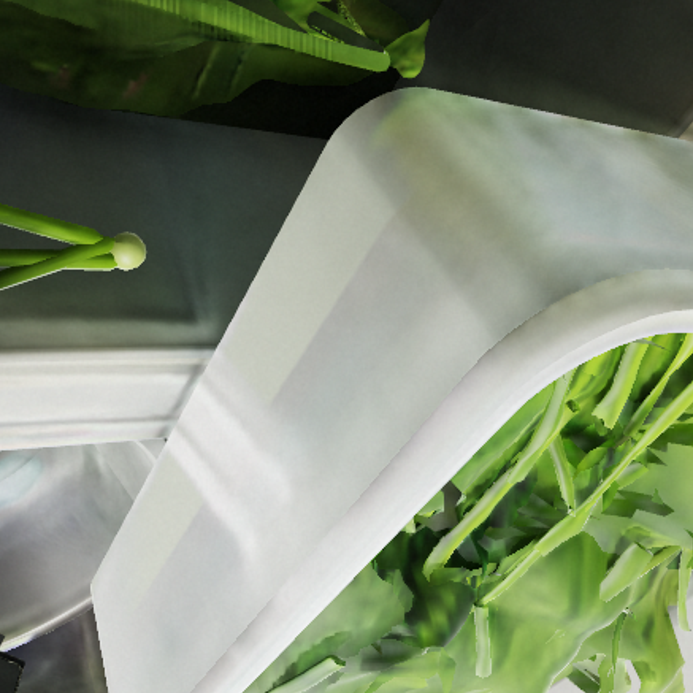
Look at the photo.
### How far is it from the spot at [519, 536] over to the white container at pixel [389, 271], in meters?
approx 0.122 m

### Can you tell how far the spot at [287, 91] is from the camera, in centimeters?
Somewhere near 37.4 cm.

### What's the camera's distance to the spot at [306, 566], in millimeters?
About 204 mm from the camera.

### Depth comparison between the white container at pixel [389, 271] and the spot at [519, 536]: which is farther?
The spot at [519, 536], by depth.

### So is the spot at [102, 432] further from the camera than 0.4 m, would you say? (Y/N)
N

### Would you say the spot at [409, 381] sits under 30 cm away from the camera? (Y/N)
Y

